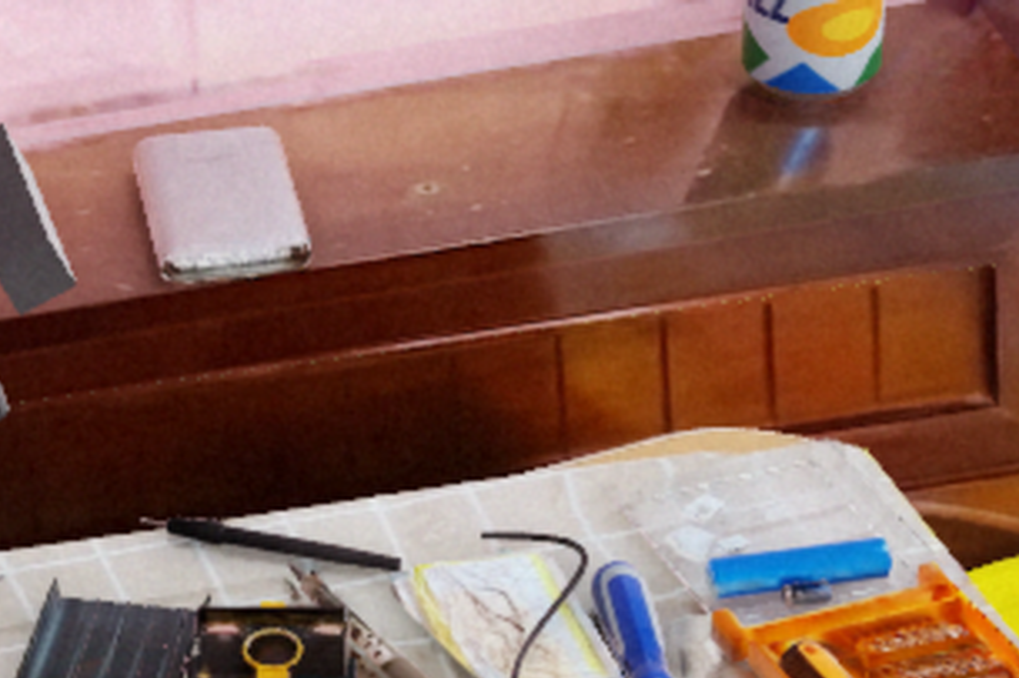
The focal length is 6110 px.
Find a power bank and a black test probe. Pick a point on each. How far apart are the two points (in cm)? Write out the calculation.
Power bank: at (242, 178), depth ≈ 267.0 cm
Black test probe: at (235, 536), depth ≈ 248.1 cm
Offset across the image ≈ 16.1 cm
Depth offset = 267.0 − 248.1 = 18.9 cm
Distance = √(offset across the image² + depth offset²) = √(16.1² + 18.9²) = 24.8 cm
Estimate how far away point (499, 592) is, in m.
2.437
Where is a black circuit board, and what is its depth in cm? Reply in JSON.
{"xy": [258, 662], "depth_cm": 237.9}
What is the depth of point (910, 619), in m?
2.413
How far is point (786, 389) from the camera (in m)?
2.764
